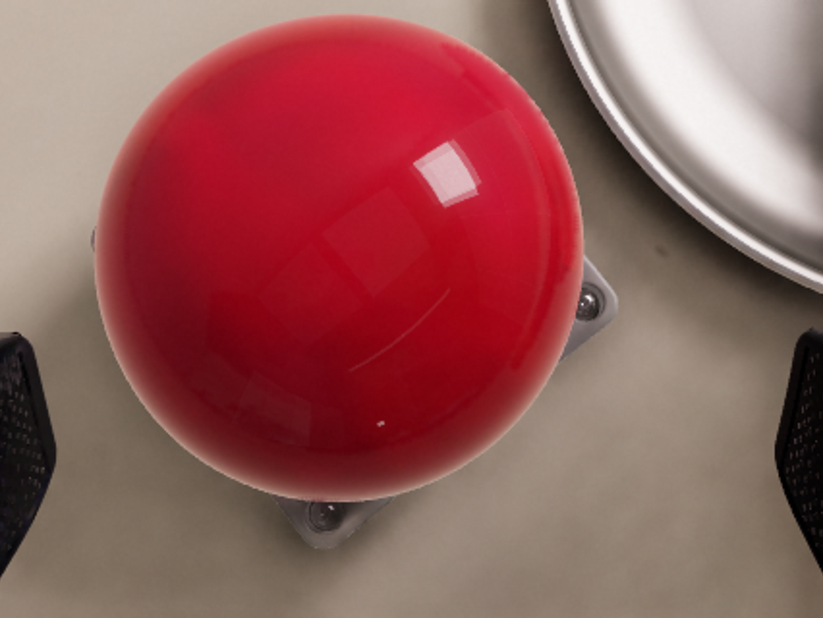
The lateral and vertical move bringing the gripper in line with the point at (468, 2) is 1 cm right and 3 cm up.
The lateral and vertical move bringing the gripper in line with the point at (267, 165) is 2 cm left and 2 cm up.
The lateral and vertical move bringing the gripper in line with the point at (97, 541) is 7 cm left and 7 cm down.
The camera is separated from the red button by 13 cm.
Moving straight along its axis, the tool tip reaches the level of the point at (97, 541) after 6 cm.
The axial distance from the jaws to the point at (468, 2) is 13 cm.
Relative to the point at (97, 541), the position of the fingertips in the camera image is higher.
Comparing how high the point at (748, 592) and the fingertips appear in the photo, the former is lower.
